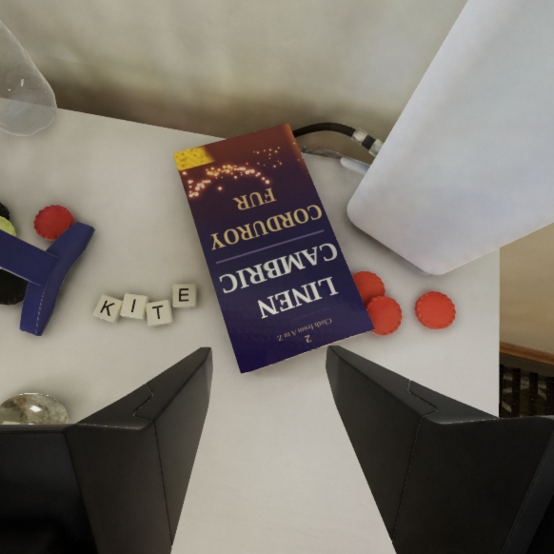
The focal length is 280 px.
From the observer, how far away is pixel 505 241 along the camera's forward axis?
0.186m

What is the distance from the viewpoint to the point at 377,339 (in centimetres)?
23.9

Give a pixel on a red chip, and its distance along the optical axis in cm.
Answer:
(438, 317), 24.5 cm

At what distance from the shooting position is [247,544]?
18.0 centimetres

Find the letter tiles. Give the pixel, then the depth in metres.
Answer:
(113, 310), 0.218 metres

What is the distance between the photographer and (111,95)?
329 millimetres

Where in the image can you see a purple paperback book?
(279, 310)

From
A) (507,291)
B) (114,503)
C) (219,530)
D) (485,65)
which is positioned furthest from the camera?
(507,291)

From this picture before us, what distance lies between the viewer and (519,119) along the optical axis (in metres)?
0.135

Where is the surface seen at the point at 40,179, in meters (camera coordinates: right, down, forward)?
(-0.220, -0.087, 0.254)

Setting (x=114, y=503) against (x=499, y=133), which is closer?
(x=114, y=503)

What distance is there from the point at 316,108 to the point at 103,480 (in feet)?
1.079

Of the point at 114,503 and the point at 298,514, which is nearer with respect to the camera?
the point at 114,503

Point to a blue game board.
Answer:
(67,247)

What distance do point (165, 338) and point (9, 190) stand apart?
0.660 feet

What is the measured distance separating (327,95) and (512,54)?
0.615ft

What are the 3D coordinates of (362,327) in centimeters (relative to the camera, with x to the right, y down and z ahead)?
(6.1, 4.1, 21.1)

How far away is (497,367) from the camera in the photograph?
0.242 meters

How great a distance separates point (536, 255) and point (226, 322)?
48.6 centimetres

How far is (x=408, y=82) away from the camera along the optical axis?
0.861 ft

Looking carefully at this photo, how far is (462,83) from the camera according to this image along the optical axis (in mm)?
137
